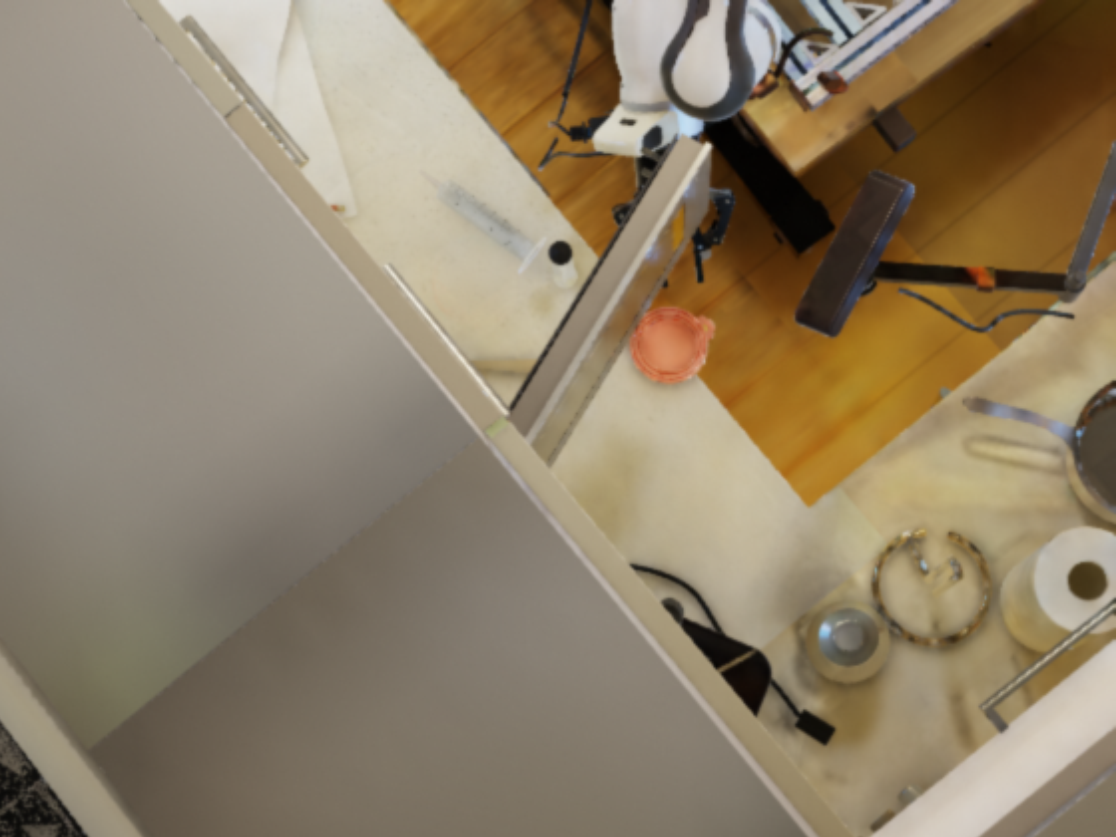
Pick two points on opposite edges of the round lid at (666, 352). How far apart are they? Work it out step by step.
Actual size ≈ 9.2 cm
Edges: (656, 380), (682, 309)
Apparent size = √((682 - 656)² + (380 - 309)²) = 76 px
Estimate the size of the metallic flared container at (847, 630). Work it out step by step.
Actual size ≈ 9.7 cm
Edges: (846, 600), (846, 683)
Apparent size = 683 - 600 = 83 px
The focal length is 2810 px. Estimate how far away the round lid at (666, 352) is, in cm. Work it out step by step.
Distance = focal length · actual size / apparent size = 2810 · 9.2 / 76 = 340.2 cm
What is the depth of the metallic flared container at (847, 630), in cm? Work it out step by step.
Distance = focal length · actual size / apparent size = 2810 · 9.7 / 83 = 328.4 cm
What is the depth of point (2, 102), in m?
2.035
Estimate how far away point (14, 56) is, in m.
2.039
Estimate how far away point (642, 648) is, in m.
1.927
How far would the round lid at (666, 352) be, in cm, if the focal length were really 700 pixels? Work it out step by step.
Distance = focal length · actual size / apparent size = 700 · 9.2 / 76 = 84.7 cm
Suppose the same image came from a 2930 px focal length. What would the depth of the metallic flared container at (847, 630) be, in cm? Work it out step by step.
Distance = focal length · actual size / apparent size = 2930 · 9.7 / 83 = 342.4 cm
